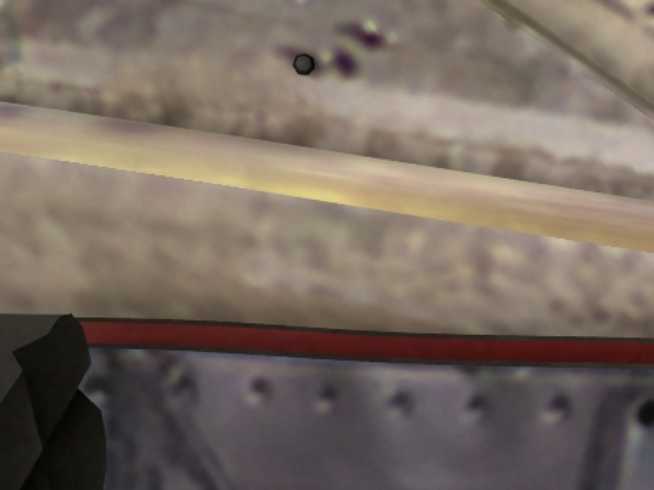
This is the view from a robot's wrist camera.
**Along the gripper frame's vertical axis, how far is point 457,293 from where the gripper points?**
0.9 inches down.

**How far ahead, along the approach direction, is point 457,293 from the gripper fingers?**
2.2 inches.

